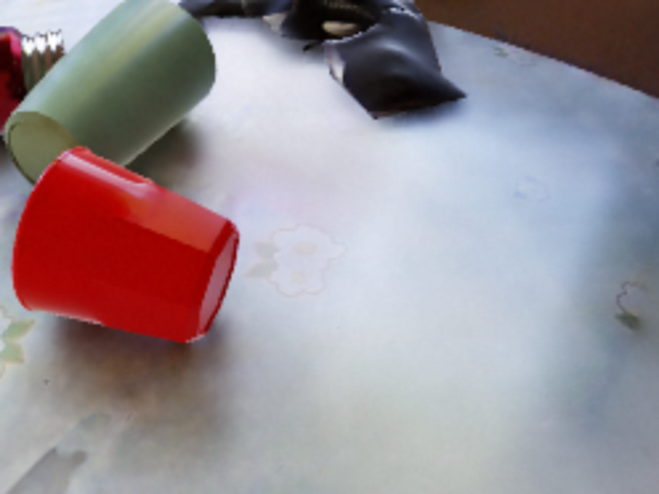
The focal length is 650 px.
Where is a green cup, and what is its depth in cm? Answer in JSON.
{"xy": [147, 41], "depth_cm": 28.8}
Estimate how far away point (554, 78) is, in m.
0.415
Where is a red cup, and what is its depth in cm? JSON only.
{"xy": [168, 253], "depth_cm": 20.7}
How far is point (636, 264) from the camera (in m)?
0.277
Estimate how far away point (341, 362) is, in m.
0.237
